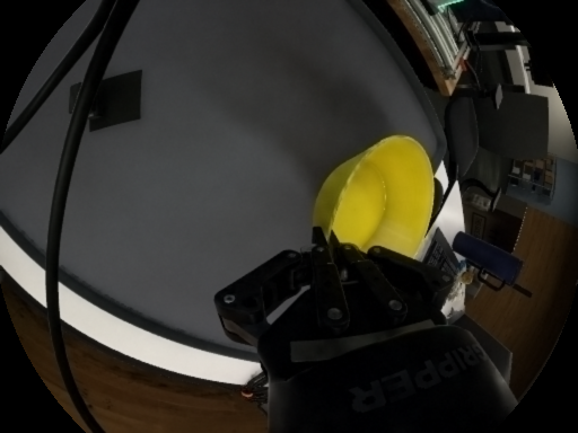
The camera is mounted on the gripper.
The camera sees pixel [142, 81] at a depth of 0.150 meters.
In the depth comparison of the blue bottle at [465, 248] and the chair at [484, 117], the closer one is the blue bottle.
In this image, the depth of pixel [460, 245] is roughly 0.507 meters.
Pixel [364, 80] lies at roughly 0.249 meters from the camera.
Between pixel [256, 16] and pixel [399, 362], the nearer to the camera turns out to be pixel [399, 362].
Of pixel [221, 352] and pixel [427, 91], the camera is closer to pixel [221, 352].
